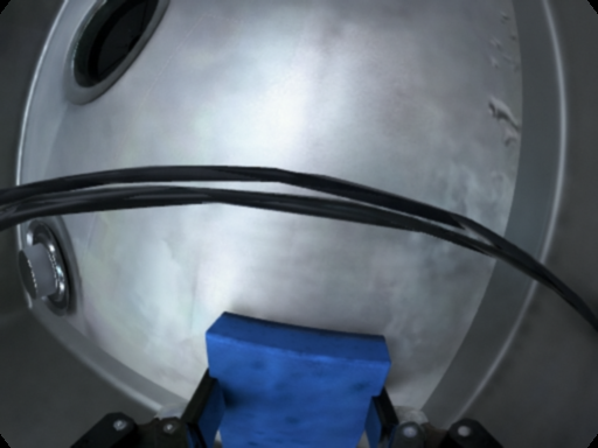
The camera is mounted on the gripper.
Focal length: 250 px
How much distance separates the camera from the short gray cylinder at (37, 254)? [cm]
approx. 11.3 cm
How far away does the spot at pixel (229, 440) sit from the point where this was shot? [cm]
approx. 9.9 cm
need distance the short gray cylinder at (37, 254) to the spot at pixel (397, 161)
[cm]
approx. 23.5 cm
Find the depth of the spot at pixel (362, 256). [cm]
approx. 9.4 cm
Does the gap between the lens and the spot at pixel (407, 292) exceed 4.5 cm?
yep
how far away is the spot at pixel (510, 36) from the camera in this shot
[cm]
approx. 6.6 cm
